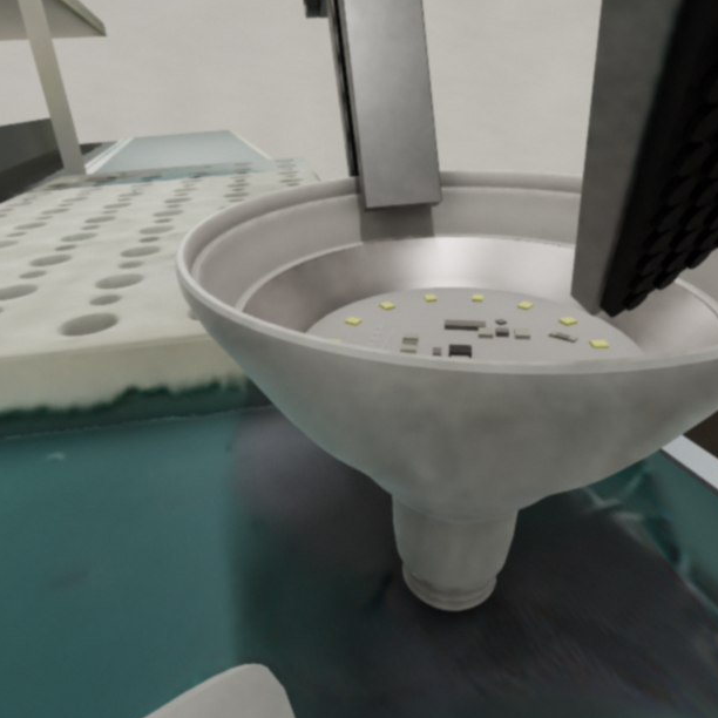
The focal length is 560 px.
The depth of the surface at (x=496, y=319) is 5.6 in.
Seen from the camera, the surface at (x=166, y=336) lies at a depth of 10.1 in.
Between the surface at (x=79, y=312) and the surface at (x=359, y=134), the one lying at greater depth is the surface at (x=79, y=312).
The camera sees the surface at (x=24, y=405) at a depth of 9.9 in.
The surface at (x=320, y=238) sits 6.2 in from the camera.
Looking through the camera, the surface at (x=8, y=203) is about 25.2 in away.
